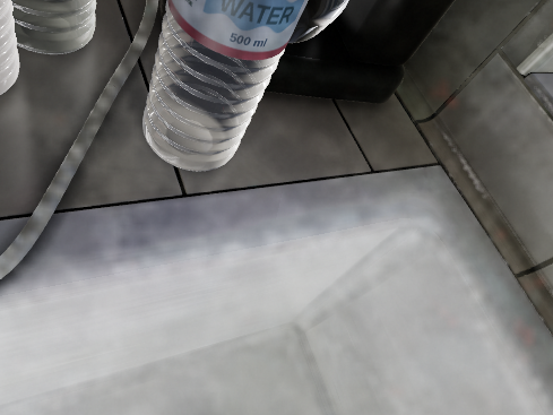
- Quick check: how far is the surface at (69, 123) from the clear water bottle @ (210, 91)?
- Approximately 103 mm.
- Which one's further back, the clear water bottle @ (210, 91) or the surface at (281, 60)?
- The surface at (281, 60).
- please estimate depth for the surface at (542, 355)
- Approximately 310 mm.
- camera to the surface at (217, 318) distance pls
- Approximately 381 mm.
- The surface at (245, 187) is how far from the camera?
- Approximately 295 mm.
